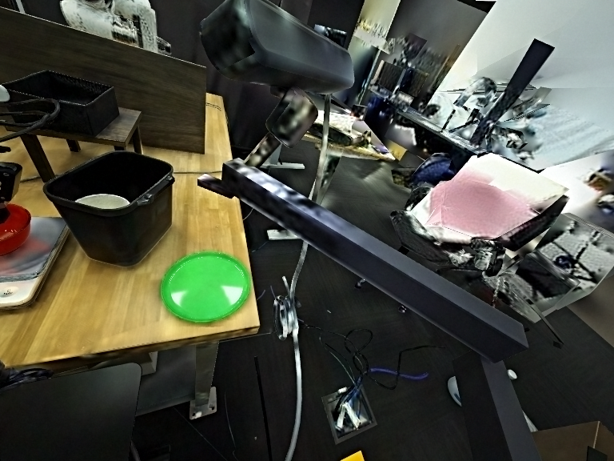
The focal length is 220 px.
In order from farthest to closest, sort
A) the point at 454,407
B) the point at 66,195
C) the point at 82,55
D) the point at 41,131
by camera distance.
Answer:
the point at 454,407 → the point at 82,55 → the point at 41,131 → the point at 66,195

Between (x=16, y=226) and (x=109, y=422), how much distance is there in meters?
0.400

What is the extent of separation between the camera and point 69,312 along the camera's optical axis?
0.381 m

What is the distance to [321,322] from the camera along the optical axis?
4.305 feet

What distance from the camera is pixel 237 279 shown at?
521 mm

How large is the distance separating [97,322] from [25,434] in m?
0.144

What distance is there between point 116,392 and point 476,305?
1.534 feet

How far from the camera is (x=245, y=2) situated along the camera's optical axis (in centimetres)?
10.6

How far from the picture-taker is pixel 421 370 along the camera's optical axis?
4.234 ft

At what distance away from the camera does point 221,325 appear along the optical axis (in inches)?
17.37

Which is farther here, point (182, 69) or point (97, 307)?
point (182, 69)

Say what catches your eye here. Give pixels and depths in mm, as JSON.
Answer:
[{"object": "green plate", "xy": [201, 284], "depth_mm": 481}, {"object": "black bin", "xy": [123, 238], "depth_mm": 405}, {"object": "dark wooden furniture", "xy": [121, 126], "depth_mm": 580}]

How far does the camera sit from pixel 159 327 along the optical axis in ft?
1.331

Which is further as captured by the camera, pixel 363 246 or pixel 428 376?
pixel 428 376

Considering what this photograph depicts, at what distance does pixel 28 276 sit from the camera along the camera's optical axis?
0.380 metres

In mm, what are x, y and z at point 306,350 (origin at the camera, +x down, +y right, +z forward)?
(626, -2, 1169)

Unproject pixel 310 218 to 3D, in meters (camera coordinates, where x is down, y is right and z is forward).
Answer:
(-0.009, 0.003, 0.171)

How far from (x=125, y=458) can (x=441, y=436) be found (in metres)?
1.366
